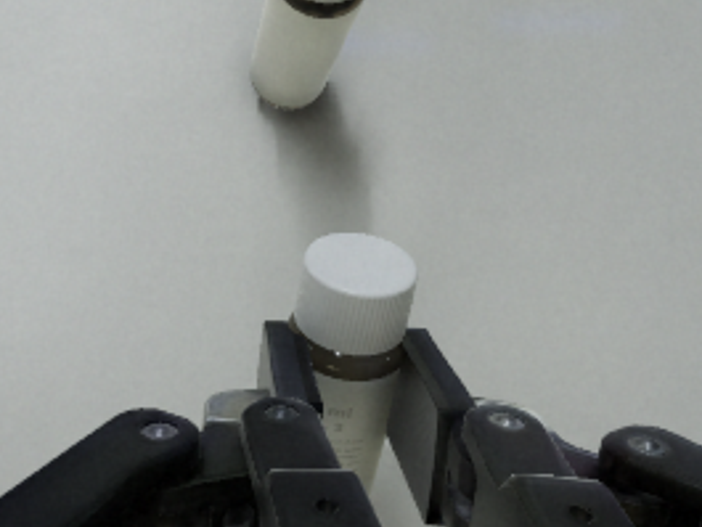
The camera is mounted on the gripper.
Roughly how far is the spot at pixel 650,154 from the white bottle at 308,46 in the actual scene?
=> Just about 123 mm.
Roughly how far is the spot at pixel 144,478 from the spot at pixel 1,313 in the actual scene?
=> Just about 144 mm.
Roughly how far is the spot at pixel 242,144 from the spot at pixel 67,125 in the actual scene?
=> Just about 53 mm.
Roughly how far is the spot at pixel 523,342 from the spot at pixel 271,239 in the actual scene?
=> Just about 80 mm.
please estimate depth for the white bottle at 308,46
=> Estimated at 219 mm.
